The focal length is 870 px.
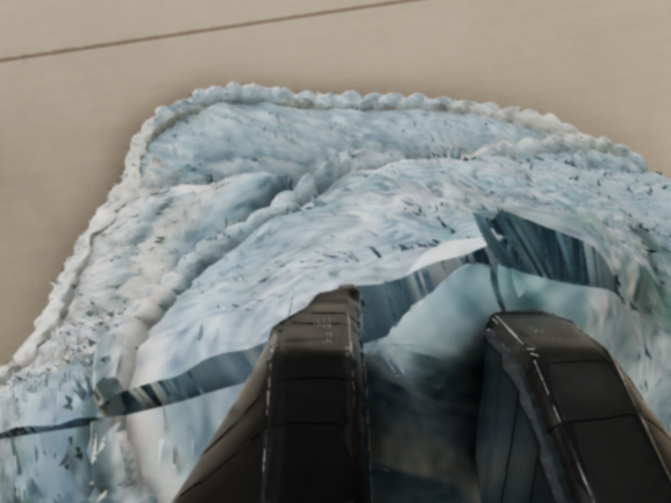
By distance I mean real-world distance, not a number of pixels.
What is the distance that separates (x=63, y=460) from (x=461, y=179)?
0.098 m

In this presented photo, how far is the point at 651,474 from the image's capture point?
63 millimetres

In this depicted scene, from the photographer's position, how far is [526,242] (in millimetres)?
113

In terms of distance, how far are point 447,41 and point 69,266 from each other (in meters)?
0.136

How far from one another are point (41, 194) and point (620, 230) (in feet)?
0.546

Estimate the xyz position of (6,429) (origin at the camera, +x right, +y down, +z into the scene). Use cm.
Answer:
(-5.4, 2.9, 14.4)

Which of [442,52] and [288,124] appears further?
[442,52]

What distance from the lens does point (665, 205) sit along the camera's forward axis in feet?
0.590

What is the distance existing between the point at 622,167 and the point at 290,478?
167mm

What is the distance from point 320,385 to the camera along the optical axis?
72 mm

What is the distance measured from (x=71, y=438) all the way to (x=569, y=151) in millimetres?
138

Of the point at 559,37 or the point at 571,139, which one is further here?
the point at 559,37

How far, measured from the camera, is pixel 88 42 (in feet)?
0.874

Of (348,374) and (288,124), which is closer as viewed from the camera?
(348,374)

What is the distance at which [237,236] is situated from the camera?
0.171m

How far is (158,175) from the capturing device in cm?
22.7

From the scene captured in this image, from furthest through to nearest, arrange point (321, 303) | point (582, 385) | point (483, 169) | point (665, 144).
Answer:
point (665, 144) → point (483, 169) → point (321, 303) → point (582, 385)

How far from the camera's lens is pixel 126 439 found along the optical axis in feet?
0.428

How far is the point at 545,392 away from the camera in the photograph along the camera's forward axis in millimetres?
72

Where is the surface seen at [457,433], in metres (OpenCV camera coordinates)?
(0.013, 0.020, 0.094)

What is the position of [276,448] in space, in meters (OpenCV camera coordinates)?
(-0.004, 0.015, 0.066)

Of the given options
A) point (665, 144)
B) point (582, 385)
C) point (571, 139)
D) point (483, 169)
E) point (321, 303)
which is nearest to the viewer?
point (582, 385)
